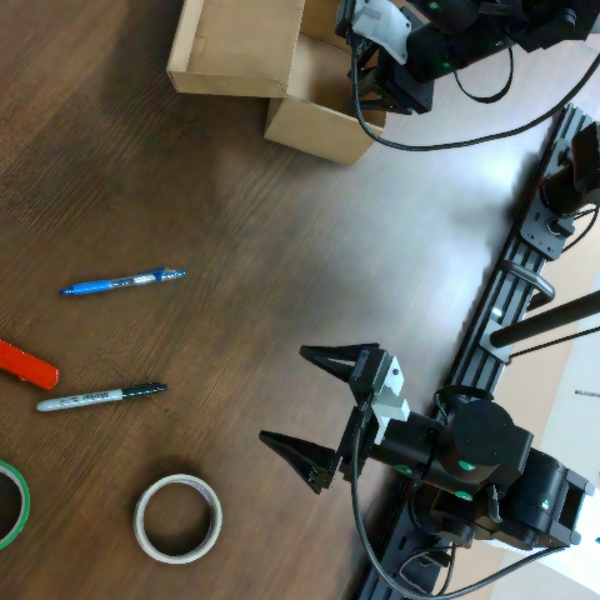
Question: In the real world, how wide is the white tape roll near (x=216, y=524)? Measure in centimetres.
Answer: 9.1 centimetres

